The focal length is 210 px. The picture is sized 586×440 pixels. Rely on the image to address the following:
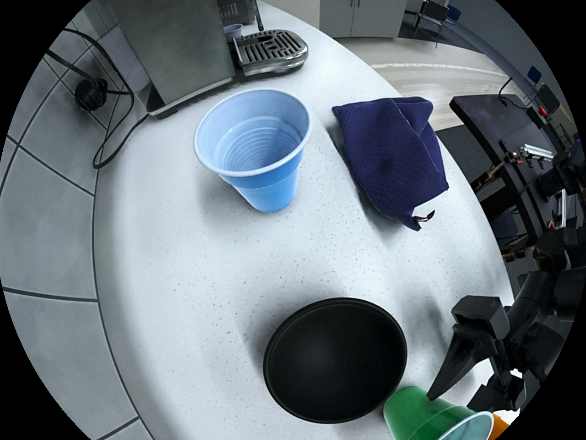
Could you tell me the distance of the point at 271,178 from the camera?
145mm

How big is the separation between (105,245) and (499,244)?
119.5cm

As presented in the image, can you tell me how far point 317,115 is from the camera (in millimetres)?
289

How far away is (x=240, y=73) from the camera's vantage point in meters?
0.294

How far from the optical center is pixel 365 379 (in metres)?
0.151

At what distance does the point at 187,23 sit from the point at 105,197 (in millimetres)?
325

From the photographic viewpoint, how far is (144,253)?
233mm

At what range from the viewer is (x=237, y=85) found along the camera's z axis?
322 millimetres

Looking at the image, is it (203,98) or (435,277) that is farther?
(203,98)

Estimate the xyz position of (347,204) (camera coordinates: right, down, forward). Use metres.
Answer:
(0.066, -0.019, 0.241)

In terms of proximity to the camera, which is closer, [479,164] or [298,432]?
[298,432]

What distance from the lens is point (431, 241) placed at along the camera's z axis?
0.221 m

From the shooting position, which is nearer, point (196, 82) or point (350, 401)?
point (350, 401)

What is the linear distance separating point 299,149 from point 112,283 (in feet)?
1.077

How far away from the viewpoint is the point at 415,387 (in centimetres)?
15.4

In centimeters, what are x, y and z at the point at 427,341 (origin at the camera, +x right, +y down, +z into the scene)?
(16.4, 14.8, 18.2)

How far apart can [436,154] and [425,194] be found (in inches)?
6.45
